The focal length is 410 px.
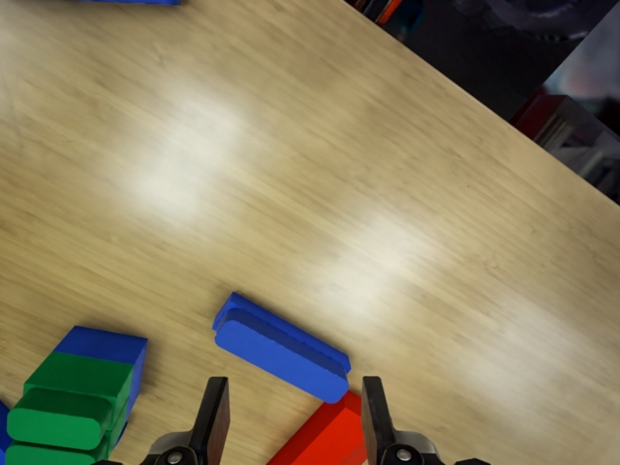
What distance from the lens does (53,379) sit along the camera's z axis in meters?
0.296

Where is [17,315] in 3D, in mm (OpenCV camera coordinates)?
(-252, 71, 351)

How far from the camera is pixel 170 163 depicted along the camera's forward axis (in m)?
0.319

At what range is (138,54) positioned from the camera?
293 millimetres

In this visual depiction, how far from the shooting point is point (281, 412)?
0.404 m

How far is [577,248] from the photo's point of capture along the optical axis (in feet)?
1.210

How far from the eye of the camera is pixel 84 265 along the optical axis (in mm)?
341

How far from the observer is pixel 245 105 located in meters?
0.309

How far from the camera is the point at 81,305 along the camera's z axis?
35.2cm

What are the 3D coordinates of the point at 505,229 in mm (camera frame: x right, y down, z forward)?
(172, -2, 358)

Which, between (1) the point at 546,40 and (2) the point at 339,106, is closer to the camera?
(2) the point at 339,106

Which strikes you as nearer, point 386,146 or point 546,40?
point 386,146

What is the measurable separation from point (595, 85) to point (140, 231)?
124.6 centimetres

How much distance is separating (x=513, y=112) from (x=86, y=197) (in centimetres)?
39.8

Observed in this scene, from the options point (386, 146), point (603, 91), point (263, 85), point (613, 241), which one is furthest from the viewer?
point (603, 91)

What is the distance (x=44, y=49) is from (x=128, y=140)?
0.079 m

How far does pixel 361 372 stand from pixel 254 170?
21.9 centimetres

